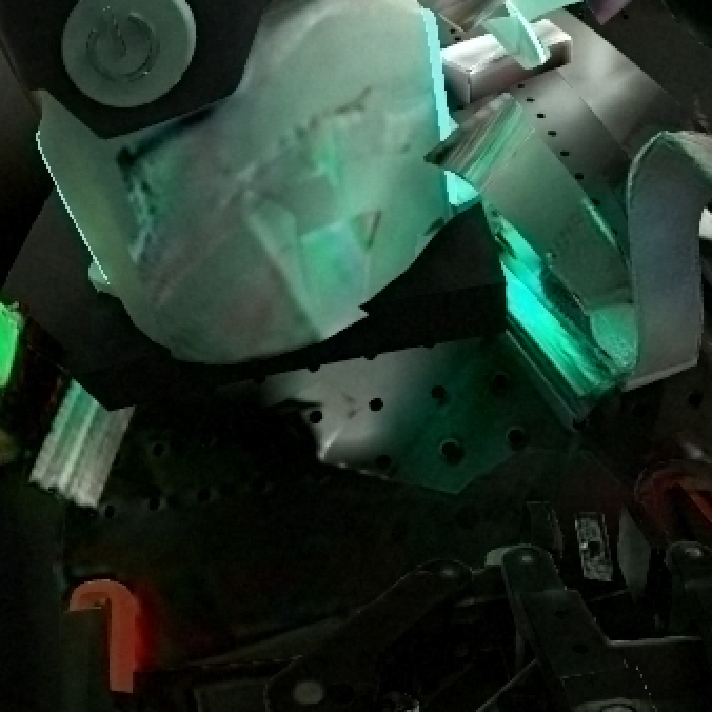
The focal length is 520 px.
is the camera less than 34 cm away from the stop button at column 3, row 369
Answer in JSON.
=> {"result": true}
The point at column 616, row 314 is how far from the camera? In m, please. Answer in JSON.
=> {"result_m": 0.178}
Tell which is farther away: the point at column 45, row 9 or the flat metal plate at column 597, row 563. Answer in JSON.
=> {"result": "flat metal plate at column 597, row 563"}
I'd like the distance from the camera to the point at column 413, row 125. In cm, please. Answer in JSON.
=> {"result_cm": 15.7}
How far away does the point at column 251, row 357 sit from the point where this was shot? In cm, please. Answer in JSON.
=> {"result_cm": 17.5}
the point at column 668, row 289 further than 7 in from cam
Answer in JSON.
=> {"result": false}
